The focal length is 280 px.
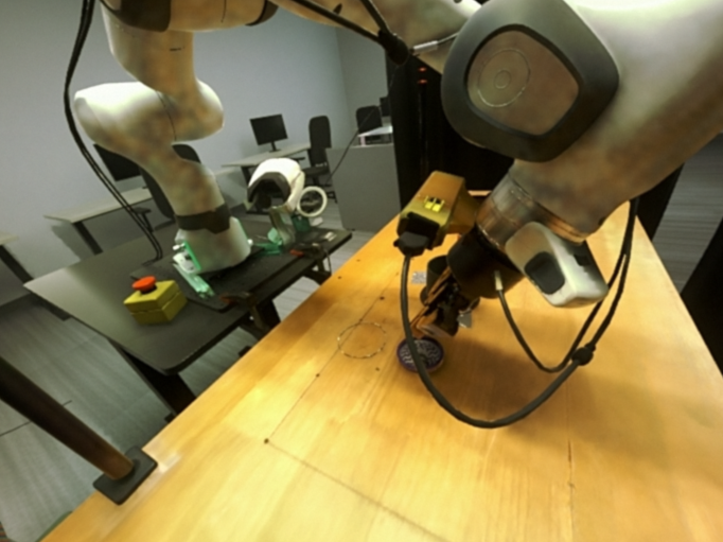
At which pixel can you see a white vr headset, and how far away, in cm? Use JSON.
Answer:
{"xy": [270, 178], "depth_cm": 73.9}

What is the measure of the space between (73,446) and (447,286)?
403 millimetres

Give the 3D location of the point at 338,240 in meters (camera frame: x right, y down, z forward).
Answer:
(-0.066, -0.087, 0.843)

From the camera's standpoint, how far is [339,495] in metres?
0.27

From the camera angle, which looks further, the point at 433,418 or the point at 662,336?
the point at 662,336

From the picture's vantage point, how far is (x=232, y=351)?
173.8 centimetres

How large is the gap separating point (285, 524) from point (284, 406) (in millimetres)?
127

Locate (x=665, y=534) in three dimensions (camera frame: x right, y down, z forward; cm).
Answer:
(24.3, 21.1, 21.0)

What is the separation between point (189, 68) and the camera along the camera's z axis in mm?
487

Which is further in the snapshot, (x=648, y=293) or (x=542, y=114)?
(x=648, y=293)

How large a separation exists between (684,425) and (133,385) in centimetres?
219.0

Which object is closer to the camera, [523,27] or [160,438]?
[523,27]

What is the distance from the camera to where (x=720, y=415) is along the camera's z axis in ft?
0.90

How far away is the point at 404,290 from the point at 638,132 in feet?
0.56

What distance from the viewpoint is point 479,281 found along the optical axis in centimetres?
26.9

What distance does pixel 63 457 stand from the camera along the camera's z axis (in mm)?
1297

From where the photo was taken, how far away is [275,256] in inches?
30.82

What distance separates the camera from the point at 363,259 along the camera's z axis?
2.249 ft
